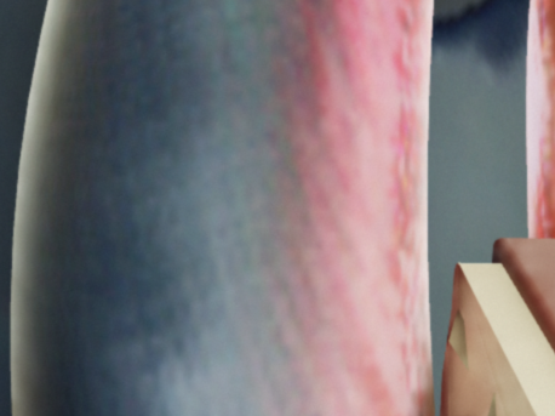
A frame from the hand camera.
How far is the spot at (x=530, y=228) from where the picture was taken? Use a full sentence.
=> From the lens, the spot at (x=530, y=228) is about 86 millimetres away.
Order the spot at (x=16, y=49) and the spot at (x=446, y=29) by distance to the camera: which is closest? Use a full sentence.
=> When the spot at (x=16, y=49) and the spot at (x=446, y=29) are compared by distance to the camera, the closer is the spot at (x=16, y=49).
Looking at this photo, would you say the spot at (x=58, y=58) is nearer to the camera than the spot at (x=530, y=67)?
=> Yes.
